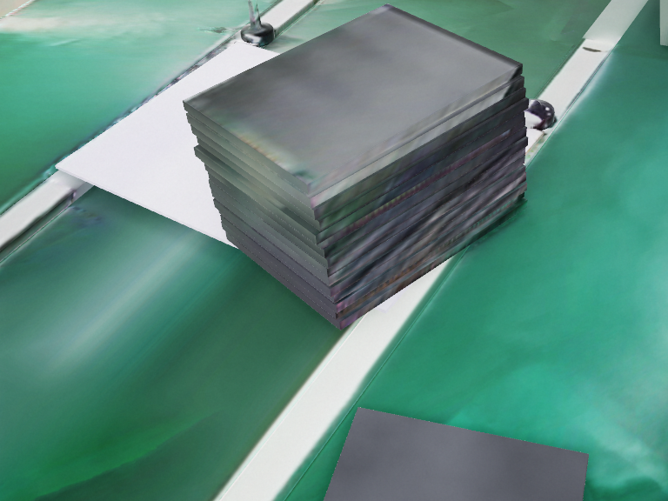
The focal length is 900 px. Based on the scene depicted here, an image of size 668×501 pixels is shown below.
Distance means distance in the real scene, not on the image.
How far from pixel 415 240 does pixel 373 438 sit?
0.20 meters

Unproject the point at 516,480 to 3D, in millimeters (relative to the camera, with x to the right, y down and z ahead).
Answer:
(141, 177, 695)

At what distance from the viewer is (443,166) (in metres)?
0.81

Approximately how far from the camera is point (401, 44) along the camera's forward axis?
876 mm

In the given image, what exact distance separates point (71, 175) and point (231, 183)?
303 mm

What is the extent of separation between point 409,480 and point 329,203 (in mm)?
231

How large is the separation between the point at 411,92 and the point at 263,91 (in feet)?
0.45

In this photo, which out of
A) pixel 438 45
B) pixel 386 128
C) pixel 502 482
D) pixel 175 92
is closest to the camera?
pixel 502 482

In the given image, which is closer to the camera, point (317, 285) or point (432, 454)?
point (432, 454)

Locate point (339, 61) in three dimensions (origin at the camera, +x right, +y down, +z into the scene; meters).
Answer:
(0.005, -0.181, 0.863)

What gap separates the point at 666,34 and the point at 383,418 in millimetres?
697

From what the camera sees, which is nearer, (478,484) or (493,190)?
(478,484)

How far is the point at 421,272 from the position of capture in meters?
0.88

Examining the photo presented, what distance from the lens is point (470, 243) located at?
0.91m

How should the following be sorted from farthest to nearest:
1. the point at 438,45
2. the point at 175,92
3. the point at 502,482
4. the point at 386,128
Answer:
the point at 175,92, the point at 438,45, the point at 386,128, the point at 502,482

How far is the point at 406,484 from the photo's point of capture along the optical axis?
0.70 m

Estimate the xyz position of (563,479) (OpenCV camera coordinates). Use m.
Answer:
(0.176, 0.176, 0.692)

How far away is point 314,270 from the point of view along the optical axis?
2.649 feet

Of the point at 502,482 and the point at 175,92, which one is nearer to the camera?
the point at 502,482

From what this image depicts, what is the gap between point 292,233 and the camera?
2.629ft

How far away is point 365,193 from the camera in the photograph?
76.5cm

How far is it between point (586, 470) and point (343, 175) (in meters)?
0.30

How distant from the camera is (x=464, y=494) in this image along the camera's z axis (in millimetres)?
690
